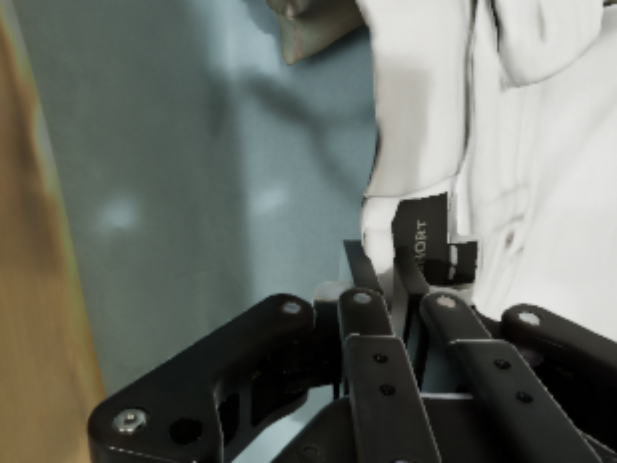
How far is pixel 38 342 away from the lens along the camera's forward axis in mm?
231

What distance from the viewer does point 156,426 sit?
3.24 inches

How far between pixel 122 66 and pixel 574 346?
0.203m

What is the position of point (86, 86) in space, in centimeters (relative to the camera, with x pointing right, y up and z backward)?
(-10.3, 6.7, -21.9)

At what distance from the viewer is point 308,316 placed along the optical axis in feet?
0.384

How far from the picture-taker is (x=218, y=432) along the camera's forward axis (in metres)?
0.083

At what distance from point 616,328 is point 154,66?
27.1cm

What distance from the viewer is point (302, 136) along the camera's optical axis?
242 mm

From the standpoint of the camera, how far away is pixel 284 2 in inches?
7.33

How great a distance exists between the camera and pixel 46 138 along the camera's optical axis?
0.247m

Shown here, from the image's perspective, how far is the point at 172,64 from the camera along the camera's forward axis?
220mm

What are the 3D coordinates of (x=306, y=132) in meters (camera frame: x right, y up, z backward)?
(-0.002, 0.049, -0.242)

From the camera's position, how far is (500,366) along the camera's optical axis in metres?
0.100

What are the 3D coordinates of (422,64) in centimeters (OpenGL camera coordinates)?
(3.4, 5.2, -15.4)
